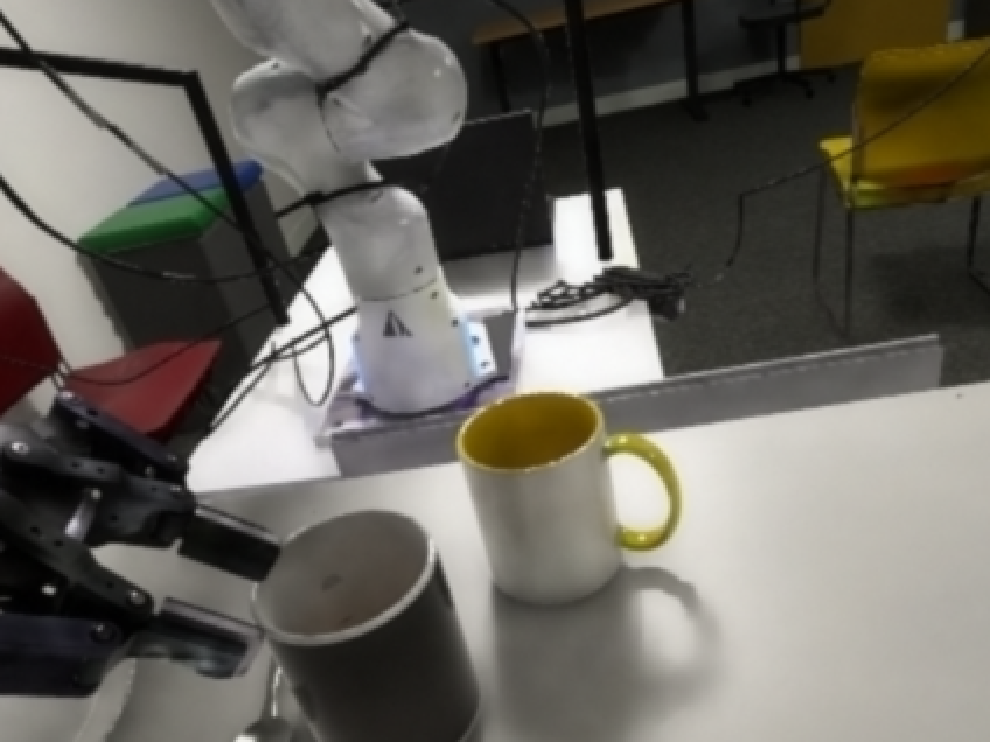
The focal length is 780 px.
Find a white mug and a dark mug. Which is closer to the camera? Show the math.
White mug: pixel (559, 486), depth ≈ 40.7 cm
Dark mug: pixel (358, 656), depth ≈ 32.7 cm
Depths: 32.7 < 40.7
Closer to the camera: dark mug
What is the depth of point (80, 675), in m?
0.247
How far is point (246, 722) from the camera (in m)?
0.426
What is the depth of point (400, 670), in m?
0.340
